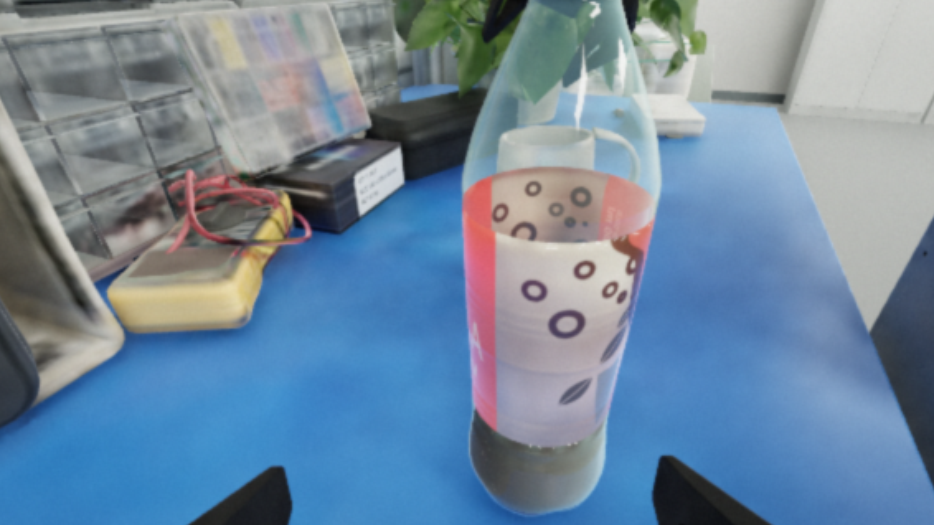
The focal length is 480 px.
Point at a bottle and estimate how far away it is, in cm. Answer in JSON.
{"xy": [558, 88], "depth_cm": 12.4}
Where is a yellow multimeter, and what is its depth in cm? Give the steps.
Pixel: (190, 273)
Endpoints: (131, 264), (254, 303)
Apparent size = √((254 − 131)² + (303 − 264)²) = 129 px
Physical size ≈ 8.6 cm
Distance from the camera = focal length × physical size ÷ apparent size = 480 × 8.6 ÷ 129 = 32.0 cm
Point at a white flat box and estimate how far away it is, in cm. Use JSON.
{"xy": [664, 109], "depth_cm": 77.2}
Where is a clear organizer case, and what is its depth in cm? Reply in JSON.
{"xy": [250, 91], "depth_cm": 43.0}
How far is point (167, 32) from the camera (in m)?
0.39
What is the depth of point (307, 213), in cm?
46.4
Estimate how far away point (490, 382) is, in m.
0.18
